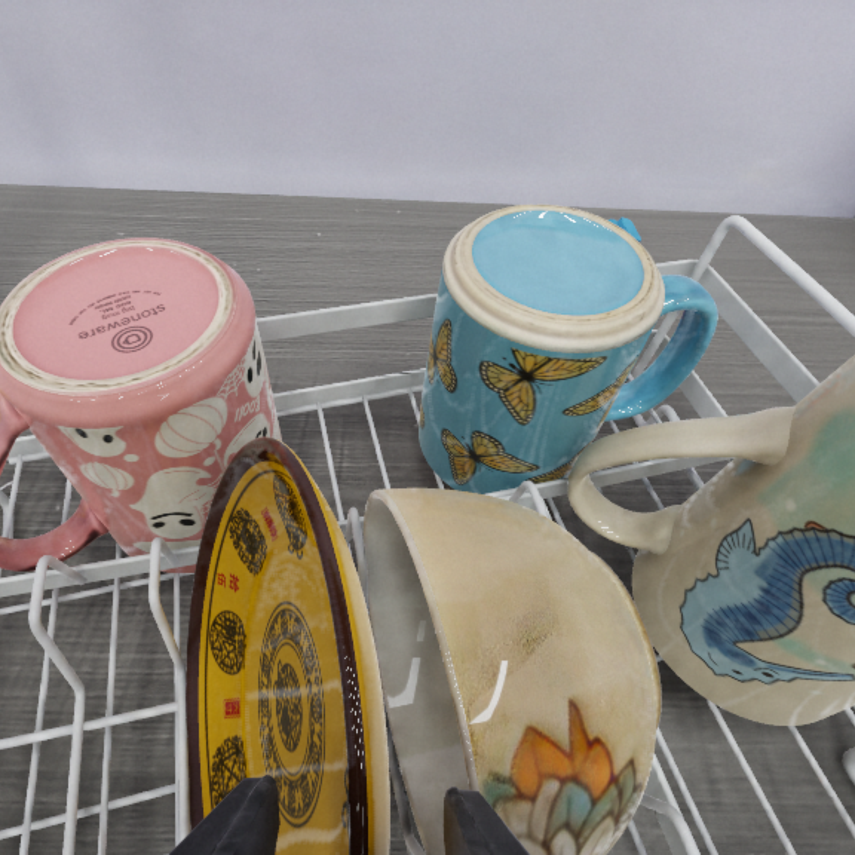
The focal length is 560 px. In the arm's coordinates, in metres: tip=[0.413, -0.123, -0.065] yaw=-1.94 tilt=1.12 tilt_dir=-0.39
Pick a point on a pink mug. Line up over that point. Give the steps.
Pink mug: at (74, 371)
Where the gripper would land: (358, 786)
Error right in the image ≈ -0.087 m
Error up in the image ≈ 0.106 m
Image right, in the arm's axes = (cos(yaw), sin(yaw)) = (cos(-1.94), sin(-1.94)) = (-0.361, -0.933)
Image up, in the arm's axes = (-sin(yaw), cos(yaw)) = (0.933, -0.361)
Move = error right × image right + error up × image up = -0.087 × (-0.361, -0.933) + 0.106 × (0.933, -0.361) = (0.130, 0.043) m
Target = tip + move = (0.413, -0.123) + (0.130, 0.043) = (0.543, -0.080) m
Distance to move = √(0.130² + 0.043²) = 0.137 m
Lined up before the move (within 0.02 m)? 0.137 ≥ 0.02, so no
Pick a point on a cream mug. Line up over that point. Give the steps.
Cream mug: at (769, 545)
Where the gripper would land: (358, 786)
Error right in the image ≈ 0.127 m
Error up in the image ≈ 0.065 m
Image right, in the arm's axes = (cos(yaw), sin(yaw)) = (cos(-1.94), sin(-1.94)) = (-0.361, -0.933)
Image up, in the arm's axes = (-sin(yaw), cos(yaw)) = (0.933, -0.361)
Move = error right × image right + error up × image up = 0.127 × (-0.361, -0.933) + 0.065 × (0.933, -0.361) = (0.015, -0.142) m
Target = tip + move = (0.413, -0.123) + (0.015, -0.142) = (0.428, -0.265) m
Distance to move = √(0.015² + (-0.142)²) = 0.143 m
Lined up before the move (within 0.02 m)? 0.143 ≥ 0.02, so no
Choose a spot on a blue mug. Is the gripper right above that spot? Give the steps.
Blue mug: at (549, 308)
Where the gripper would land: (358, 786)
Error right in the image ≈ 0.066 m
Error up in the image ≈ 0.145 m
Image right, in the arm's axes = (cos(yaw), sin(yaw)) = (cos(-1.94), sin(-1.94)) = (-0.361, -0.933)
Image up, in the arm's axes = (-sin(yaw), cos(yaw)) = (0.933, -0.361)
Move = error right × image right + error up × image up = 0.066 × (-0.361, -0.933) + 0.145 × (0.933, -0.361) = (0.111, -0.114) m
Target = tip + move = (0.413, -0.123) + (0.111, -0.114) = (0.524, -0.237) m
Distance to move = √(0.111² + (-0.114)²) = 0.159 m
Lined up (within 0.02 m)? 0.159 ≥ 0.02, so no
